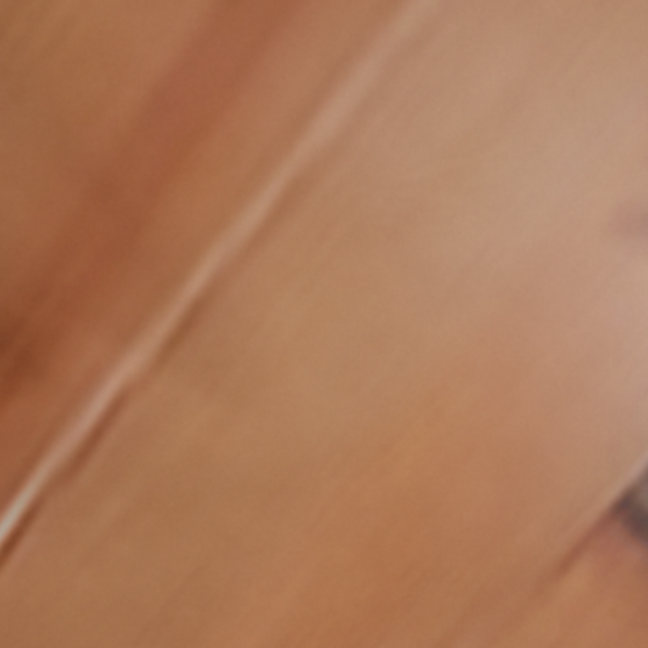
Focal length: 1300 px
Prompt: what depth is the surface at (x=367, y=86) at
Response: 159 mm

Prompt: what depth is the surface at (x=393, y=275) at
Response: 172 mm

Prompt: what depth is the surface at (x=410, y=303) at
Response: 175 mm

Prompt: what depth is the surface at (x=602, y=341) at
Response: 183 mm

